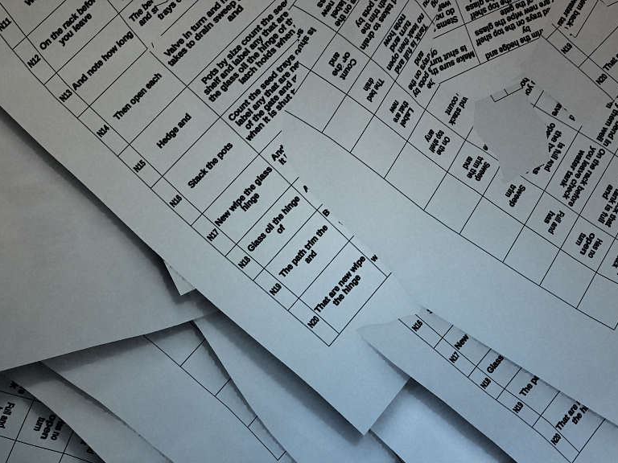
distance from the spot at (61, 109) to the white printed sheet @ (162, 174) is roughly four centimetres
From where the picture was taken, the spot at (563, 104) is about fifty-four centimetres away.
Taking depth into account, the spot at (563, 104) and the spot at (176, 242) are fifteen centimetres apart.
From the lens, the spot at (127, 331) is about forty-nine centimetres away.
The real-world distance between the spot at (70, 278) and the spot at (188, 244) is approximately four centimetres.
The image puts the white printed sheet @ (162, 174) at a depth of fifty-one centimetres.
